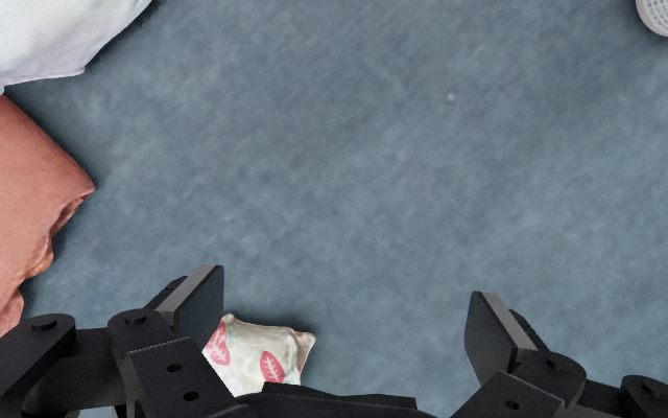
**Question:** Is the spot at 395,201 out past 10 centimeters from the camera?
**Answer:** Yep

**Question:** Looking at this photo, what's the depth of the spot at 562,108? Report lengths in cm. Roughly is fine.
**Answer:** 22

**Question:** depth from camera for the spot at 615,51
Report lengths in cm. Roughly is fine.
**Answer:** 22

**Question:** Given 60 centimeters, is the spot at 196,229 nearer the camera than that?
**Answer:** Yep

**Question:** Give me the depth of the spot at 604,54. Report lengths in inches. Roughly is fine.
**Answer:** 9

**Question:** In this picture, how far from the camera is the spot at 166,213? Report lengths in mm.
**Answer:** 249

